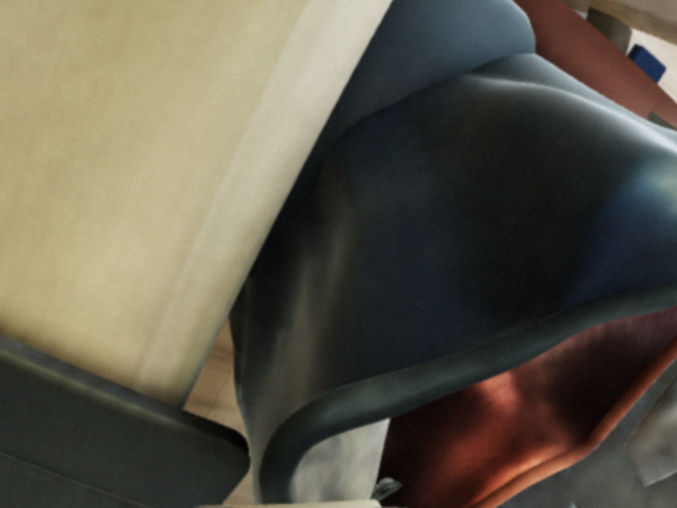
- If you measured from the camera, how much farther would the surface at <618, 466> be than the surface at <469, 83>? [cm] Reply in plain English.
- That's about 5 cm.
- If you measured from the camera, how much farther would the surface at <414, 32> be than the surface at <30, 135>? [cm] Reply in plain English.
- That's about 6 cm.
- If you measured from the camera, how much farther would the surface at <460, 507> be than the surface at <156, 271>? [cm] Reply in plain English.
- That's about 6 cm.
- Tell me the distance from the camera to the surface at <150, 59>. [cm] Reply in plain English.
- Close to 17 cm.
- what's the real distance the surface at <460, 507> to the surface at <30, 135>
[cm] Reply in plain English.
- My estimate is 24 cm.
